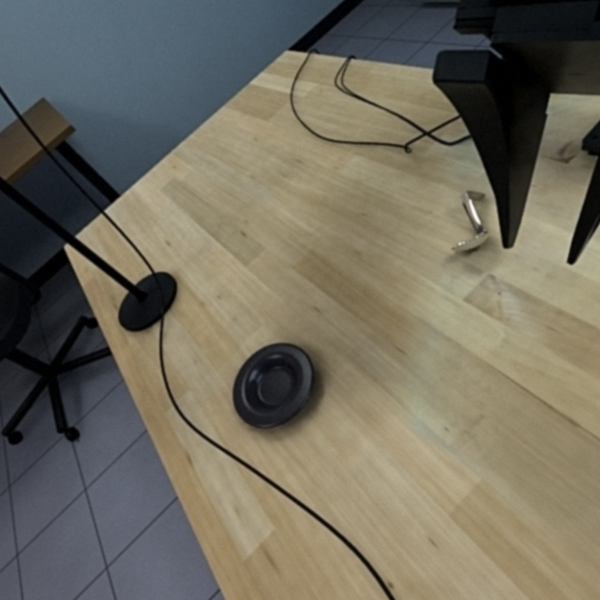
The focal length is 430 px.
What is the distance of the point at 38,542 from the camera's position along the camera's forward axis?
1.526 m

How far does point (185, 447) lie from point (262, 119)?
0.717 m

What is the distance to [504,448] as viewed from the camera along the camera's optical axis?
15.05 inches

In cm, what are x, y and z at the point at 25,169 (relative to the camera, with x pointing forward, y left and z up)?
(166.4, 107.2, 51.0)

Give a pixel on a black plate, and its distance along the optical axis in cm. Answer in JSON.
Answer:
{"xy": [275, 401], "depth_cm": 50.8}

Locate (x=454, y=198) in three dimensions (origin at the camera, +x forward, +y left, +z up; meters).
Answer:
(0.573, -0.208, 0.137)

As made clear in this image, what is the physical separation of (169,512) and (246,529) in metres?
1.081

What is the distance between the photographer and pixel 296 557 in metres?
0.407

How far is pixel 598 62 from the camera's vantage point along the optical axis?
0.148 metres

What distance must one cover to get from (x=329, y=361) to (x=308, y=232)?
235 mm

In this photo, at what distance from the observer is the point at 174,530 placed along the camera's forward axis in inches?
52.01

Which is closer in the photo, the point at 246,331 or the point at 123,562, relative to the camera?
the point at 246,331

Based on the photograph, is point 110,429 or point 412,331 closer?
point 412,331

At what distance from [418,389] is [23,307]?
1.615 metres

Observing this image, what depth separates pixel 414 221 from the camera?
22.85 inches

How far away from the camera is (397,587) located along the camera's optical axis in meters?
0.360

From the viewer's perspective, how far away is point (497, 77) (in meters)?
0.154

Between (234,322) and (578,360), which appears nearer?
(578,360)
